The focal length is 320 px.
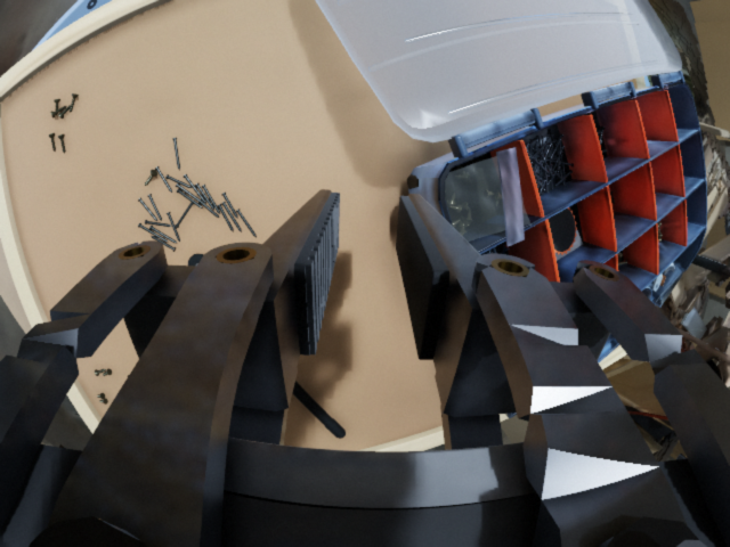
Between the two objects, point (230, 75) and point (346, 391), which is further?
point (346, 391)

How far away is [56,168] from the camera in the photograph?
140 mm

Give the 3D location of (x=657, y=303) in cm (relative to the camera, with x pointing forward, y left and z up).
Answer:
(23.7, -30.5, -3.1)

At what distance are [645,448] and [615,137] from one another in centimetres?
26.0

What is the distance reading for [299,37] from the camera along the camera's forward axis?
0.503 ft

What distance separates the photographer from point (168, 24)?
0.13 m

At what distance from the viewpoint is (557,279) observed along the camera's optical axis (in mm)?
167

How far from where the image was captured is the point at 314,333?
6.1 cm

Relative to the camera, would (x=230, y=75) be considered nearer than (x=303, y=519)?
No

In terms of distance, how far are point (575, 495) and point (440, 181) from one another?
0.450 feet

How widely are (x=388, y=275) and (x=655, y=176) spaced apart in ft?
0.86

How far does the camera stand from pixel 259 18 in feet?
0.47

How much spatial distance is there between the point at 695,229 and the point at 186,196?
43.3 centimetres

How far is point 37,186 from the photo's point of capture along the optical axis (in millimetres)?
139

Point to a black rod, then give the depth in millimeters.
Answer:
(341,432), 230 millimeters

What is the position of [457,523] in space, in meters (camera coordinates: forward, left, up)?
(0.017, -0.006, -0.017)

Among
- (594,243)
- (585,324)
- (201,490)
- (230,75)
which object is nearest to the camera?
(201,490)

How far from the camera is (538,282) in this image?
40 millimetres
